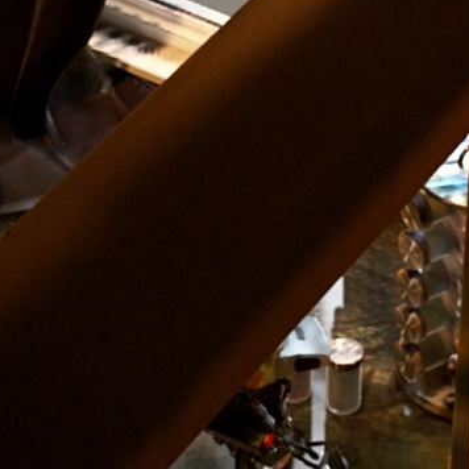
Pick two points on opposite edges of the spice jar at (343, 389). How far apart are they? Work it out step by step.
Real size ≈ 4.1 cm
Opposite edges: (325, 389), (360, 389)
Size in pixels = 360 − 325 = 35 px
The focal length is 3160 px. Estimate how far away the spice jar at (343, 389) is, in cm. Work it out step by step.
Depth = focal length × real size / size in pixels = 3160 × 4.1 / 35 = 370.2 cm
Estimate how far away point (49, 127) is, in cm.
403.2
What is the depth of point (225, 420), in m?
3.420
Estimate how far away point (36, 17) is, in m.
3.980
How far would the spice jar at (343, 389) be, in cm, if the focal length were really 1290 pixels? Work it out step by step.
Depth = focal length × real size / size in pixels = 1290 × 4.1 / 35 = 151.1 cm
